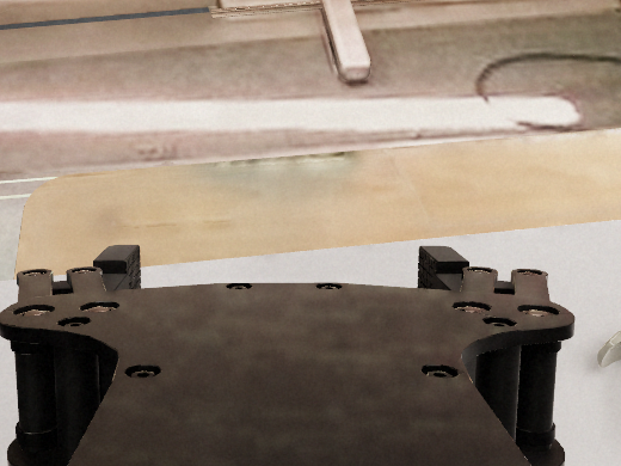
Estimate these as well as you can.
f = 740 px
If I'm looking through this camera, how far away is pixel x=252, y=443?
(a) 3.5cm
(b) 1.7cm
(c) 7.3cm
(d) 0.8cm

c

I'd like the distance from the camera to pixel x=219, y=454.
(a) 7.1cm
(b) 1.5cm
(c) 3.3cm

a

Taking 20cm as the threshold, is pixel x=442, y=386 beyond it from the camera?
(a) No
(b) Yes

a

which one closer to camera, pixel x=422, y=367 or pixel x=500, y=322?
(a) pixel x=422, y=367
(b) pixel x=500, y=322

a

What's the distance to pixel x=200, y=13 from the camera position?
(a) 173.4cm
(b) 57.7cm
(c) 100.0cm
(d) 33.3cm

a

For this image, determine the depth of pixel x=554, y=449.
(a) 44.8cm
(b) 18.9cm
(c) 12.2cm
(d) 29.1cm

c

How long would a straight line from pixel x=442, y=386 to pixel x=219, y=454 be?
(a) 3.0cm
(b) 1.6cm
(c) 0.4cm
(d) 0.8cm

a

